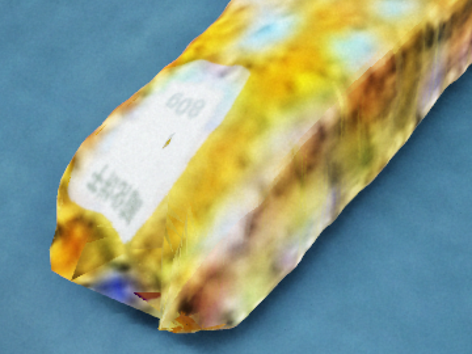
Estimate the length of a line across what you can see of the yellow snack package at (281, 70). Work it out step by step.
Real size: about 6.1 cm
Edges: (221, 13), (382, 167)
Apparent size = sqrt((382 - 221)^2 + (167 - 13)^2) = 223 px
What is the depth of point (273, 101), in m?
0.132
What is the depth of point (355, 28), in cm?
13.7
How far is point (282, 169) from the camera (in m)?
0.128
